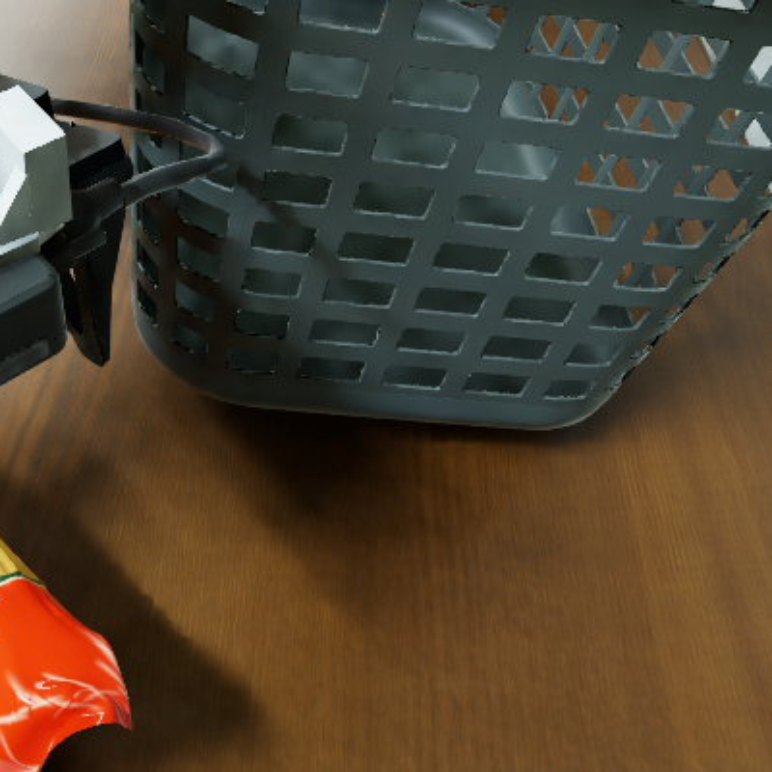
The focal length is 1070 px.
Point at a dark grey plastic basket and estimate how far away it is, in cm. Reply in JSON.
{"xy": [390, 118], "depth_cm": 33.5}
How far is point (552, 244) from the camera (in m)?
0.380
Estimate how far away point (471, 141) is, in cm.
34.3
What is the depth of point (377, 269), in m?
0.387
